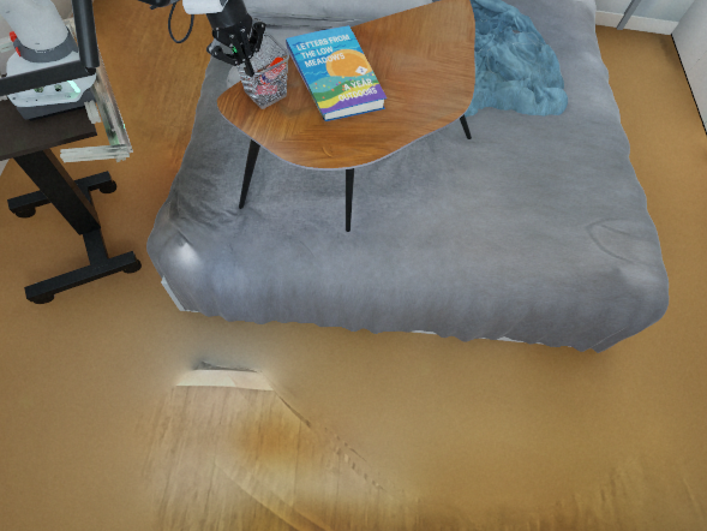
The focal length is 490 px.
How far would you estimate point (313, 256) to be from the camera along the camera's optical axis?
1501mm

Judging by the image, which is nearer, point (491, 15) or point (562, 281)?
point (562, 281)

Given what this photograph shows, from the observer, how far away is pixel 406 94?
3.885 ft

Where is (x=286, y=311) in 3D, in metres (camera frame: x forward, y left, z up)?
(1.686, 0.225, -0.158)

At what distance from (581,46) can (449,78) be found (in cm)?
120.6

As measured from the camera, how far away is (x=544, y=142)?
1749 millimetres

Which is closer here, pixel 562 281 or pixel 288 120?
pixel 288 120

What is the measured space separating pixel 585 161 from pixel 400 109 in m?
0.912

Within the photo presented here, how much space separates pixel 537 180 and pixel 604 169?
0.882ft

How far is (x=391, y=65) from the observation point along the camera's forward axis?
1.223m

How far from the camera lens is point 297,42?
1167 mm

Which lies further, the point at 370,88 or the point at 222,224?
the point at 222,224

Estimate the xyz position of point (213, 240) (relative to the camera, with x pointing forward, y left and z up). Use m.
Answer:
(1.506, 0.424, 0.075)

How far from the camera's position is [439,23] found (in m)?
1.302

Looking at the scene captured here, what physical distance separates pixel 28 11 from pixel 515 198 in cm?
143.2

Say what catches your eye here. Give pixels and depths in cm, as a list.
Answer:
- blue colourful book (336, 85): 113.0 cm
- mesh pencil holder (262, 103): 113.1 cm

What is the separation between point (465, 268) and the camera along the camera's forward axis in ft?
4.961

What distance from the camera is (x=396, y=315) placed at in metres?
1.652
